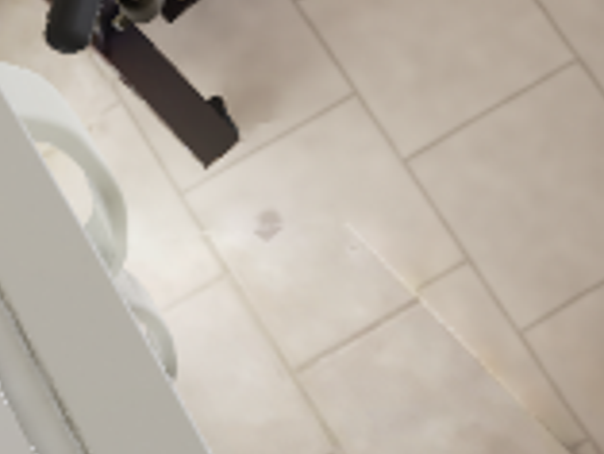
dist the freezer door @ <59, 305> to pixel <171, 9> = 1649 millimetres
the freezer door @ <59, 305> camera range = 862 millimetres
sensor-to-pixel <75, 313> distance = 860 millimetres
